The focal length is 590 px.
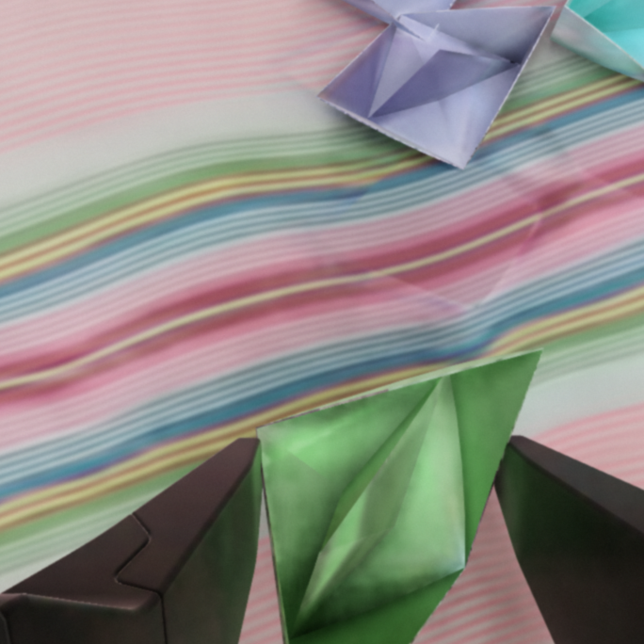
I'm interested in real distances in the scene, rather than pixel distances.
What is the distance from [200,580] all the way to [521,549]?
2.14 inches

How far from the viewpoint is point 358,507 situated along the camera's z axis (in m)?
0.10

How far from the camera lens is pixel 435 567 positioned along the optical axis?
113 mm

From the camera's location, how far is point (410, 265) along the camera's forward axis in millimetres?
176

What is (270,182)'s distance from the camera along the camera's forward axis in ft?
0.56

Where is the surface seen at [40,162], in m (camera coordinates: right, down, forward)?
(-0.080, -0.045, 0.168)

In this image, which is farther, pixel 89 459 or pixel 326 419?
pixel 89 459

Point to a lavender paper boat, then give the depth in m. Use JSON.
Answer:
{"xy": [445, 86], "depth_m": 0.173}

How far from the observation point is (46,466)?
0.16 meters

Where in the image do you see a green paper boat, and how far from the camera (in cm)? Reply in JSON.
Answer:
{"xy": [404, 511], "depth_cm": 11.2}

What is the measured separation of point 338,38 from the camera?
176 mm

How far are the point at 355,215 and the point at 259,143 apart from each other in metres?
0.03

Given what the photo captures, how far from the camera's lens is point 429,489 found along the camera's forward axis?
0.376 feet

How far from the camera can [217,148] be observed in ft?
0.55

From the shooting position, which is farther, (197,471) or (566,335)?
(566,335)

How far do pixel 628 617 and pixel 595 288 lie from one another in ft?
0.41

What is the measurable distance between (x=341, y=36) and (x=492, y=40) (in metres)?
0.04

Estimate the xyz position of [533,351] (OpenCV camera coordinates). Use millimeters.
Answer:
(33, 5, 93)
